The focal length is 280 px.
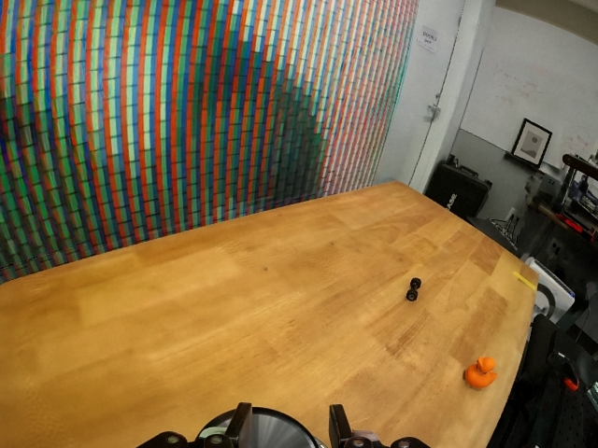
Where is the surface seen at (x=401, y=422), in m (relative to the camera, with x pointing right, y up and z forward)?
(0.126, -0.245, 0.262)

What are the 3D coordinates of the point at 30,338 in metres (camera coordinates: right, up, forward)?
(-0.367, -0.156, 0.224)

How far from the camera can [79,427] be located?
17.1cm

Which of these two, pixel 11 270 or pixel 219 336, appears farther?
pixel 11 270

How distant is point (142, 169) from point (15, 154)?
320 millimetres

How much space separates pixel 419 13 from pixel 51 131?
5.739 feet

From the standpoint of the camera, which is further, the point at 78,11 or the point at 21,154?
the point at 21,154

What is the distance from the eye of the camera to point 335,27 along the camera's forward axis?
2.327 feet

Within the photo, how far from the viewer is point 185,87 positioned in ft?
1.803

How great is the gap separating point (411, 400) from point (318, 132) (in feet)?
2.720

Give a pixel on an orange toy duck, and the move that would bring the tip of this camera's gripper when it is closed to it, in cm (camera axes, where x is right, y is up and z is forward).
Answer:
[476,378], offset (26.4, -11.6, 16.8)

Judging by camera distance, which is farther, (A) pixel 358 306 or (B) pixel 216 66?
(B) pixel 216 66

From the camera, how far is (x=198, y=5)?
1.482 feet

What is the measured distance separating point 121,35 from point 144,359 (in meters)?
0.591

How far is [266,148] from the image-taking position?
0.803 m

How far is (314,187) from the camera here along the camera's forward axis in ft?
3.431

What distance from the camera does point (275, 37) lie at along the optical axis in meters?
0.618

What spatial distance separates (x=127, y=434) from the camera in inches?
7.46
